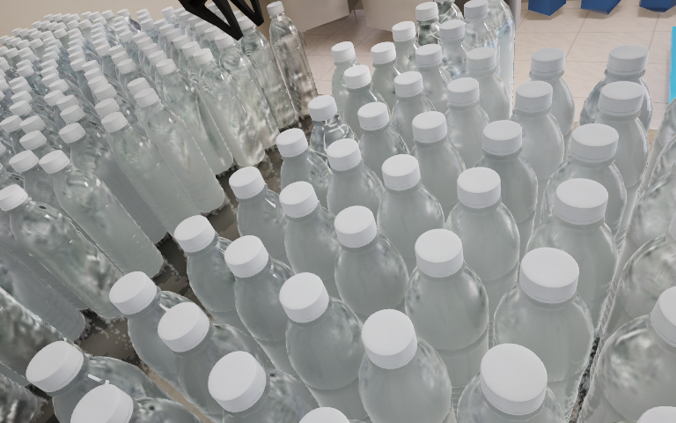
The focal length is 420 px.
depth check: point (385, 398) vs the filled bottle near (84, 273), which is farther
The filled bottle near (84, 273).
depth check: point (496, 208) vs the water bottle near (135, 157), which is farther
The water bottle near (135, 157).
depth check: point (545, 232) vs point (89, 328), which is farther
Point (89, 328).
